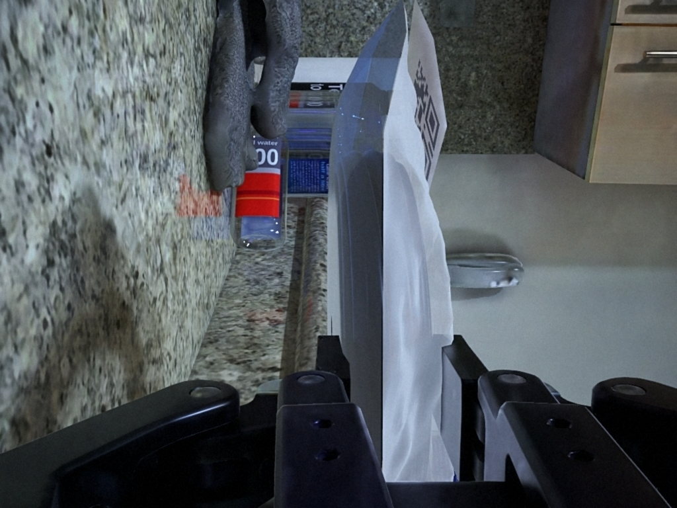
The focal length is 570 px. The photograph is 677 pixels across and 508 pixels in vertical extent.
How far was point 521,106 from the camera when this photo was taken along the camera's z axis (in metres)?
1.295

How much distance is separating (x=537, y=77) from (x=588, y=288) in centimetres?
56.6

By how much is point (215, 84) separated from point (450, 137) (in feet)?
2.964

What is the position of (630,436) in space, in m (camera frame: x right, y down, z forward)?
(0.048, 0.030, 0.094)

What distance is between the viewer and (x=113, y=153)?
0.908ft

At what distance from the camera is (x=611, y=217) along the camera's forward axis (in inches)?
56.04

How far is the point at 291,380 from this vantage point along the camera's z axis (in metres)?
0.104

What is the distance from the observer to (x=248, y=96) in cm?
55.0

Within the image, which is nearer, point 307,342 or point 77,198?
point 77,198

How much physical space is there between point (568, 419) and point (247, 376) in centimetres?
37.9

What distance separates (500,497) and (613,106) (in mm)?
1072

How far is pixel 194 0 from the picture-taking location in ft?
1.500

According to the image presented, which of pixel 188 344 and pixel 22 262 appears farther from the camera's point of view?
pixel 188 344

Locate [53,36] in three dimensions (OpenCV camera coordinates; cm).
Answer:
(-10.7, -8.1, 21.5)

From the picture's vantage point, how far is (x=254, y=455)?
0.097 meters

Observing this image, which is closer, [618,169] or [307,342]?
[307,342]

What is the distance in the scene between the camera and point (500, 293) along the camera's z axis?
1490 millimetres
